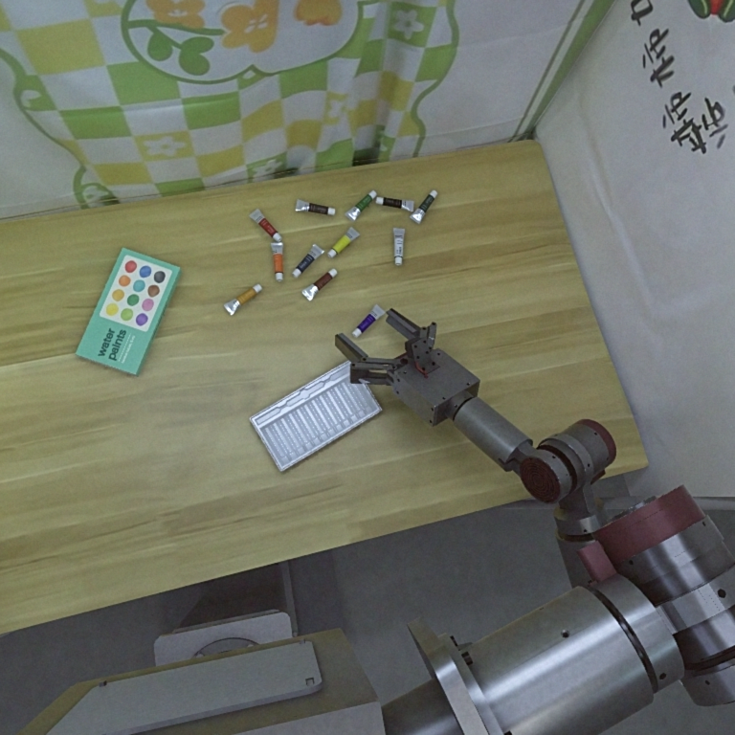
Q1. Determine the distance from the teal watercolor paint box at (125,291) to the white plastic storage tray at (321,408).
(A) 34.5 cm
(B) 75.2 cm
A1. A

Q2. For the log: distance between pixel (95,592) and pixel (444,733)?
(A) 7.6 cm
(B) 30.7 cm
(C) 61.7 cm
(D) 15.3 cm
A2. C

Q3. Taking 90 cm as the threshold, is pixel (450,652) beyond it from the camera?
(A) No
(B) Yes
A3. A

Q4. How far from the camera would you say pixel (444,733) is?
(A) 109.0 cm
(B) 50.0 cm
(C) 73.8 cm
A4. B

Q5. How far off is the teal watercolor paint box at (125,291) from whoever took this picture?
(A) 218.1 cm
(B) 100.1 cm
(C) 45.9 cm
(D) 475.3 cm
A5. B

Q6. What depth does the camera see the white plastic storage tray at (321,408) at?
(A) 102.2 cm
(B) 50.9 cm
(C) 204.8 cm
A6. A

